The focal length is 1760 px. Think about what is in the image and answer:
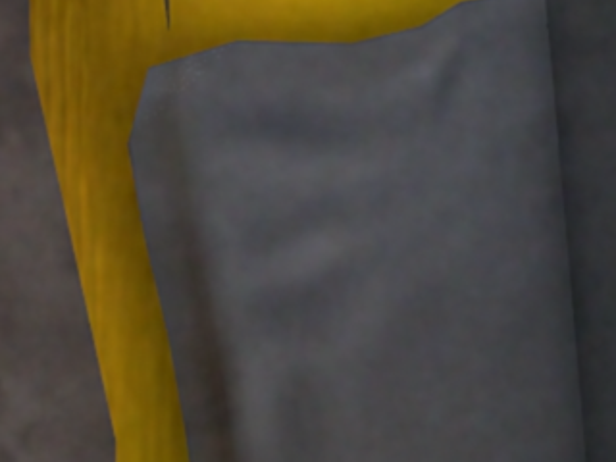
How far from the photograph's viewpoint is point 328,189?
138 millimetres

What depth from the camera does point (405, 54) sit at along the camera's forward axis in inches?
5.56

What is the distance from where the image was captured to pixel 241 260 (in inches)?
5.34

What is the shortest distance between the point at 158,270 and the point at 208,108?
0.013m

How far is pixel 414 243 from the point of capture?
0.143 m

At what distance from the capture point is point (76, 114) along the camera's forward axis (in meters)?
0.154

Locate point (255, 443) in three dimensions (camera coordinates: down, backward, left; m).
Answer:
(0.017, -0.138, 0.004)

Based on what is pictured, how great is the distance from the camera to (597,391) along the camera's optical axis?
0.152 m

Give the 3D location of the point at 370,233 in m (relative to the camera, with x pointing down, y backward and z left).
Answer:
(0.000, -0.141, -0.005)

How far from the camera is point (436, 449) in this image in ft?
0.478

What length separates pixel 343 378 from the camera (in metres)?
0.141

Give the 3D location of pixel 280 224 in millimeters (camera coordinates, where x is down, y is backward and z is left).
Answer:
(-1, -137, 2)

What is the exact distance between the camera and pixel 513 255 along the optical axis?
14.8 centimetres
